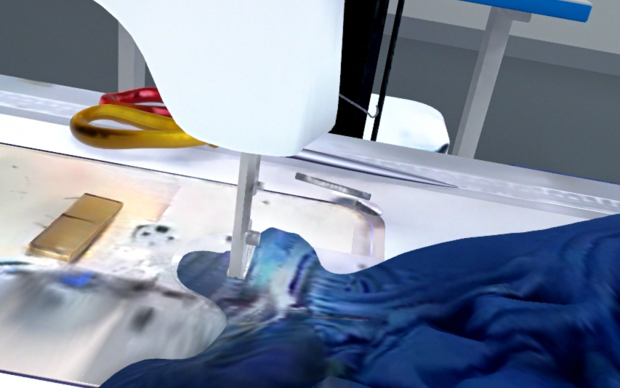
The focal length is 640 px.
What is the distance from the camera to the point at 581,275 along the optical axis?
31.6 centimetres

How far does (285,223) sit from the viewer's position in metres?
0.367

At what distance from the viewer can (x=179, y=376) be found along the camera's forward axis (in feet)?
0.761

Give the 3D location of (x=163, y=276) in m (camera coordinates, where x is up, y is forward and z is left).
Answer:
(-0.040, 0.307, 0.070)

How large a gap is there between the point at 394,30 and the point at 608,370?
83.9cm

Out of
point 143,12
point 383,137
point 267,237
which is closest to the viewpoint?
point 143,12

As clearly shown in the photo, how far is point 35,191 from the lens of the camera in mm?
360

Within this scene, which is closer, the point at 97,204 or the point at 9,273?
the point at 9,273

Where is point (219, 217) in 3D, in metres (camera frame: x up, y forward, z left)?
(-0.013, 0.363, 0.051)

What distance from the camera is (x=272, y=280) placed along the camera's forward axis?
1.028 ft

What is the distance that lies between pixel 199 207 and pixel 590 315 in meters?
0.213

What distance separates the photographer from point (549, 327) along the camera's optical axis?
0.919ft

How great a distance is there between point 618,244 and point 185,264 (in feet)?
0.773

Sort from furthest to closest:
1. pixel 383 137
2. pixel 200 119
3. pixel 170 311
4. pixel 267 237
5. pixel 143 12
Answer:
pixel 383 137 → pixel 267 237 → pixel 170 311 → pixel 200 119 → pixel 143 12

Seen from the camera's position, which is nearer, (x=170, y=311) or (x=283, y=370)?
(x=283, y=370)

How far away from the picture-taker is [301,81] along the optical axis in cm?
22.3

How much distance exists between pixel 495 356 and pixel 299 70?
0.477ft

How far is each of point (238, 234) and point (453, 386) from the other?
0.383 ft

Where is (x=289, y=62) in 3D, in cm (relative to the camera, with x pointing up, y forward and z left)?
(4.5, 21.8, 0.7)

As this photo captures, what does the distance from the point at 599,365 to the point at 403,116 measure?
47.29 inches

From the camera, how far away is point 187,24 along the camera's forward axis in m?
0.215

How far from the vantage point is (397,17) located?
1.019 m

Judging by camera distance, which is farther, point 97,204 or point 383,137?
point 383,137
